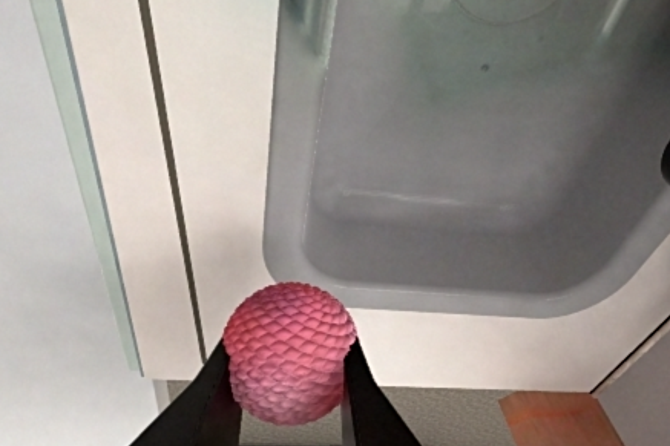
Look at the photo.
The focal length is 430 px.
grip width for the pink ball at column 270, row 353:
1.3 inches.
the pink ball at column 270, row 353 observed depth:
4.2 inches.
